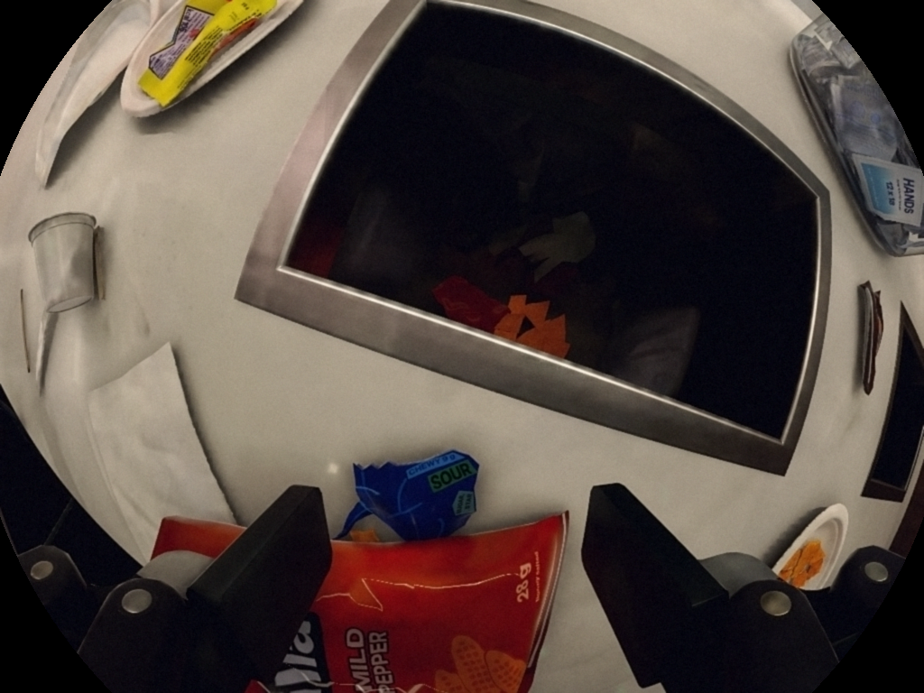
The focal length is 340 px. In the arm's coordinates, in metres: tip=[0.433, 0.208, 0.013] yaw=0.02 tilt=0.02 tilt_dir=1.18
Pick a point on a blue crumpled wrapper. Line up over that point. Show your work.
Blue crumpled wrapper: pixel (422, 502)
Spot straight below the gripper: (458, 459)
Error right in the image: about -0.012 m
Error up in the image: about -0.016 m
Image right, in the arm's axes = (cos(yaw), sin(yaw)) = (cos(0.02), sin(0.02)) = (1.000, 0.020)
Image up, in the arm's axes = (-sin(yaw), cos(yaw)) = (-0.020, 1.000)
Move = error right * image right + error up * image up = -0.012 * (1.000, 0.020) + (-0.016) * (-0.020, 1.000) = (-0.012, -0.016) m
Goal = tip + move = (0.433, 0.208) + (-0.012, -0.016) = (0.421, 0.192) m
Length of the move = sqrt((-0.012)^2 + (-0.016)^2) = 0.02000 m
Already lined up (within 0.02 m)? 0.02000 >= 0.02, so no
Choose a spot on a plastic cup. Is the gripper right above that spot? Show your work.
Plastic cup: pixel (85, 268)
Spot straight below the gripper: (458, 459)
Error right in the image: about -0.203 m
Error up in the image: about 0.080 m
Image right, in the arm's axes = (cos(yaw), sin(yaw)) = (cos(0.02), sin(0.02)) = (1.000, 0.020)
Image up, in the arm's axes = (-sin(yaw), cos(yaw)) = (-0.020, 1.000)
Move = error right * image right + error up * image up = -0.203 * (1.000, 0.020) + 0.080 * (-0.020, 1.000) = (-0.205, 0.076) m
Goal = tip + move = (0.433, 0.208) + (-0.205, 0.076) = (0.228, 0.284) m
Length of the move = sqrt((-0.205)^2 + 0.076^2) = 0.219 m
Lined up (within 0.02 m)? 0.219 >= 0.02, so no
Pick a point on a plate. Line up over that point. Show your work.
Plate: pixel (781, 559)
Spot straight below the gripper: (458, 459)
Error right in the image: about 0.192 m
Error up in the image: about -0.092 m
Image right, in the arm's axes = (cos(yaw), sin(yaw)) = (cos(0.02), sin(0.02)) = (1.000, 0.020)
Image up, in the arm's axes = (-sin(yaw), cos(yaw)) = (-0.020, 1.000)
Move = error right * image right + error up * image up = 0.192 * (1.000, 0.020) + (-0.092) * (-0.020, 1.000) = (0.194, -0.088) m
Goal = tip + move = (0.433, 0.208) + (0.194, -0.088) = (0.627, 0.120) m
Length of the move = sqrt(0.194^2 + (-0.088)^2) = 0.213 m
Already lined up (within 0.02 m)? 0.213 >= 0.02, so no
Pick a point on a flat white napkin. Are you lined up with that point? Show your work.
Flat white napkin: pixel (148, 485)
Spot straight below the gripper: (458, 459)
Error right in the image: about -0.163 m
Error up in the image: about -0.036 m
Image right, in the arm's axes = (cos(yaw), sin(yaw)) = (cos(0.02), sin(0.02)) = (1.000, 0.020)
Image up, in the arm's axes = (-sin(yaw), cos(yaw)) = (-0.020, 1.000)
Move = error right * image right + error up * image up = -0.163 * (1.000, 0.020) + (-0.036) * (-0.020, 1.000) = (-0.162, -0.039) m
Goal = tip + move = (0.433, 0.208) + (-0.162, -0.039) = (0.271, 0.169) m
Length of the move = sqrt((-0.162)^2 + (-0.039)^2) = 0.167 m
Lined up (within 0.02 m)? 0.167 >= 0.02, so no
